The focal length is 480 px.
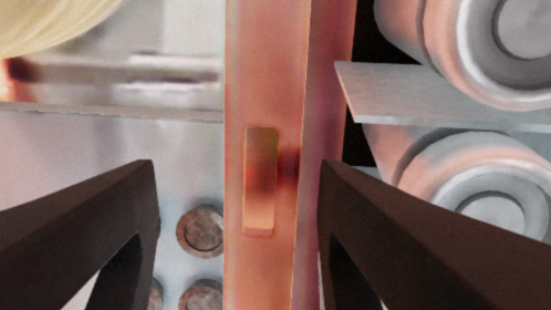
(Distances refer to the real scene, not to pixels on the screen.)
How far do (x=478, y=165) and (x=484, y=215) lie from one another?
1.2 centimetres

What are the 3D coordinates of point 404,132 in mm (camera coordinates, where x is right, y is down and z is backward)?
(33, -6, -124)

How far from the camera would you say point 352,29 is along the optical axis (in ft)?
0.57

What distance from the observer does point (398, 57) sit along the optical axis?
17.3 centimetres

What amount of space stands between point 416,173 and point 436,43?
0.091 ft

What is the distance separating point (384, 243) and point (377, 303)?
2.8 cm

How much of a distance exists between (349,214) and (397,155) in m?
0.06

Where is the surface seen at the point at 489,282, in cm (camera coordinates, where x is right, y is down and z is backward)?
(1.4, 0.9, -3.3)

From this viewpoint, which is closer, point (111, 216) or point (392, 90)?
point (111, 216)

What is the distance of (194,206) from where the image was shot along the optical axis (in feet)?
0.68

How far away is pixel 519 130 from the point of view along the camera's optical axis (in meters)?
0.10

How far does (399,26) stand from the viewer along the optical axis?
0.12 meters

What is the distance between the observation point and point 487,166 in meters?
0.09

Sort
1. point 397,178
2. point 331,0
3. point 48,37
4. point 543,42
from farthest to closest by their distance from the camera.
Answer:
point 331,0, point 48,37, point 397,178, point 543,42

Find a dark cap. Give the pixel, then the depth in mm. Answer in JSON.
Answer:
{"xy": [195, 228], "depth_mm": 201}

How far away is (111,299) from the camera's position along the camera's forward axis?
72mm

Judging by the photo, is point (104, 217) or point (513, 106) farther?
point (513, 106)

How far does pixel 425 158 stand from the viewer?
10.4 centimetres
